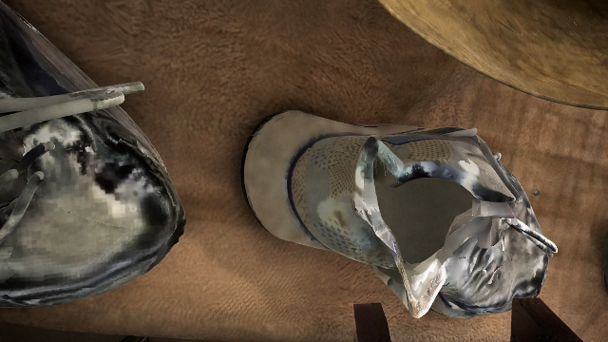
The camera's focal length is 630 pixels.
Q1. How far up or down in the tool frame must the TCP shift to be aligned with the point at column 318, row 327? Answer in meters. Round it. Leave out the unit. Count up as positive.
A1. -0.11

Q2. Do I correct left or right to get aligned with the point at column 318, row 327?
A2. left

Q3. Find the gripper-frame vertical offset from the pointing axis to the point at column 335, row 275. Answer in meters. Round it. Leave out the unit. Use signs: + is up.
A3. -0.07

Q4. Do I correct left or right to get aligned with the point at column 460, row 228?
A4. right

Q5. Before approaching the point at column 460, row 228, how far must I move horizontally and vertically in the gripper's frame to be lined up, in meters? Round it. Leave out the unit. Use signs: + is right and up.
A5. (0.05, -0.02)

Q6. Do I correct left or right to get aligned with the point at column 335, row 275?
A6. left

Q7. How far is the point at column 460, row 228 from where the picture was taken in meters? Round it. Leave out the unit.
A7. 0.35

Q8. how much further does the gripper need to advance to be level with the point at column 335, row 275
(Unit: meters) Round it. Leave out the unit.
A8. 0.25

